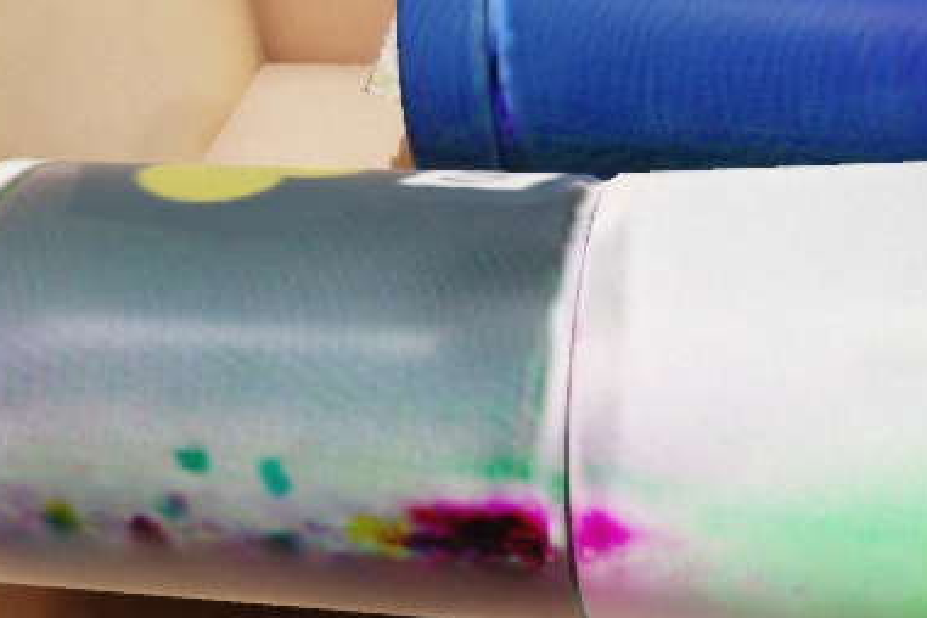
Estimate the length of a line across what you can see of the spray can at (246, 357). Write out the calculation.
True span ≈ 6.0 cm
Opposite edges: (236, 600), (255, 165)
Apparent span = √((255 - 236)² + (600 - 165)²) = 435 px
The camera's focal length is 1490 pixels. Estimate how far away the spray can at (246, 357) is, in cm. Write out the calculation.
Distance from the camera = focal length × true span / apparent span = 1490 × 6.0 / 435 = 20.6 cm
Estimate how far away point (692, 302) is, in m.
0.18
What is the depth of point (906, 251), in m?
0.18
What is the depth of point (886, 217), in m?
0.18
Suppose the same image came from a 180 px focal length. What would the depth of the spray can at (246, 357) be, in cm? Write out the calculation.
Distance from the camera = focal length × true span / apparent span = 180 × 6.0 / 435 = 2.5 cm
